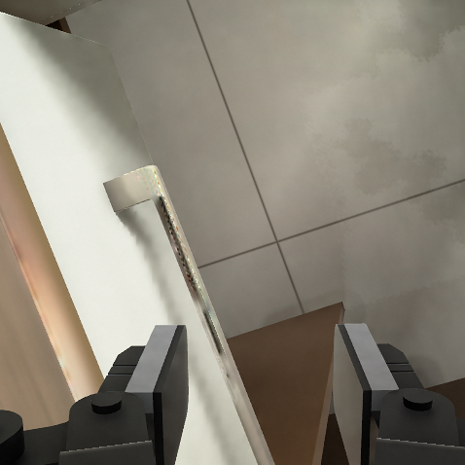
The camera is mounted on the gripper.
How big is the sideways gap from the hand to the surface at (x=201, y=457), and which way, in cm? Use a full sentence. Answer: The sideways correction needed to align the end effector with the surface at (x=201, y=457) is 3.0 centimeters to the left.
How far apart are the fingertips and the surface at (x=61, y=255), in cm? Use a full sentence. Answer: The distance separating the surface at (x=61, y=255) from the fingertips is 15.7 centimeters.
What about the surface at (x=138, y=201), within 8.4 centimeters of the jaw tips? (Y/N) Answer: N.
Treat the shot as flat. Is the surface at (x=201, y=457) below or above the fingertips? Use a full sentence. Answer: In the shot, the surface at (x=201, y=457) is below the fingertips.
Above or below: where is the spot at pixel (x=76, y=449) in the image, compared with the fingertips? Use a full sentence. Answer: The spot at pixel (x=76, y=449) appears below the fingertips in the image.
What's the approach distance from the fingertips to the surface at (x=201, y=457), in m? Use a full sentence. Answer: Depth-wise, along the approach, the surface at (x=201, y=457) lies in front of the fingers by 0.175 meters.
